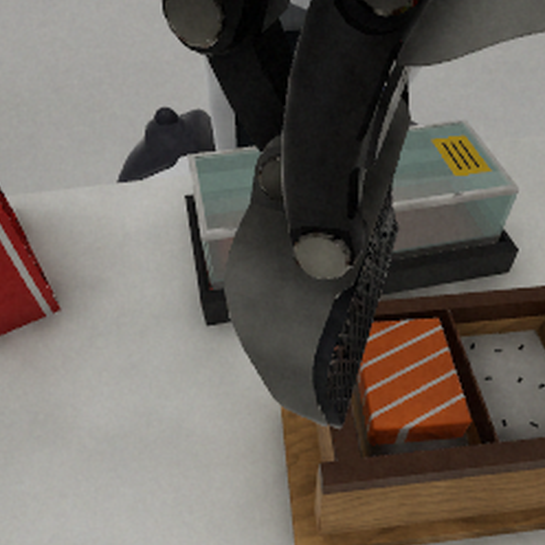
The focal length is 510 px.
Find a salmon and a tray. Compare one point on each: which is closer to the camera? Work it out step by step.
Salmon: at (427, 383), depth ≈ 15.1 cm
Tray: at (458, 269), depth ≈ 24.6 cm
Compare the depths: 15.1 < 24.6
Closer to the camera: salmon
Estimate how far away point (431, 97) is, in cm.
171.5
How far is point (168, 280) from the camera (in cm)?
25.4
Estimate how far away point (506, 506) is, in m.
0.170
